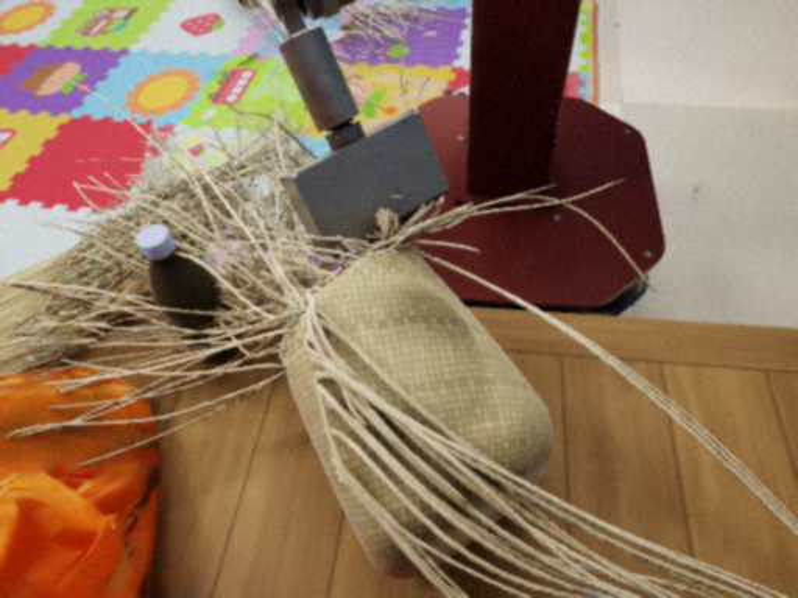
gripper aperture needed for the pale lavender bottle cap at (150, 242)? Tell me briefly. I'd put it at 1.2 in.
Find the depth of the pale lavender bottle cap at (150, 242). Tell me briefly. 21.5 in from the camera.
